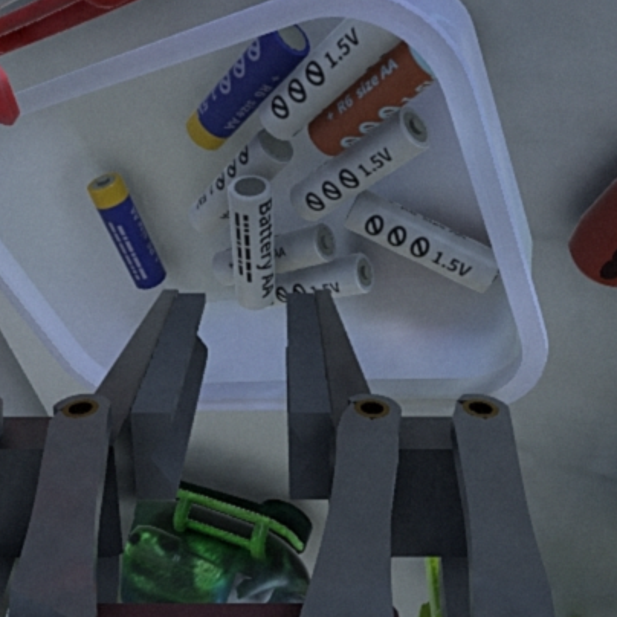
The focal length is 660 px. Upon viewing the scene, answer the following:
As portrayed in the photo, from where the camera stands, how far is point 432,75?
0.545ft

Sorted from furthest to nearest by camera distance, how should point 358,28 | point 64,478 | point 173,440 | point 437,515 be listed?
point 358,28, point 173,440, point 437,515, point 64,478

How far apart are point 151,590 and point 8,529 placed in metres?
0.251

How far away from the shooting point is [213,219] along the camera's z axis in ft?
0.748

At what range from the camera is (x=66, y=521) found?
0.086m

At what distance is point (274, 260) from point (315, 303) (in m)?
0.058

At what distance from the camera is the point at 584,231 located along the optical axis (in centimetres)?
18.0

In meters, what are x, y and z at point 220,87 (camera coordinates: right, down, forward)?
(-0.027, -0.067, 0.192)

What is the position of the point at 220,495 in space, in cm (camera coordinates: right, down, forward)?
(-5.2, 10.7, 38.8)

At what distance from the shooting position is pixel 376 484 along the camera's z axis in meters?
0.095

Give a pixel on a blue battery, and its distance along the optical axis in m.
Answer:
(249, 80), 0.184 m

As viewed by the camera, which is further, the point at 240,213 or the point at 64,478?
the point at 240,213

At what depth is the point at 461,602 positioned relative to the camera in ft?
0.366

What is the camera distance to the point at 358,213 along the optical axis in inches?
8.05

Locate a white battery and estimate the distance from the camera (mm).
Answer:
(359, 162), 191 mm

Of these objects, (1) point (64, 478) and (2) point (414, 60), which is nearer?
(1) point (64, 478)

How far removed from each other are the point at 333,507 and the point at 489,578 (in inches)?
0.82

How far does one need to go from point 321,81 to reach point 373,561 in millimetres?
131

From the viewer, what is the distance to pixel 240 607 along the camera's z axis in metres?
0.080

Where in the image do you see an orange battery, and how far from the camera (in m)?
(333, 135), 0.187 m
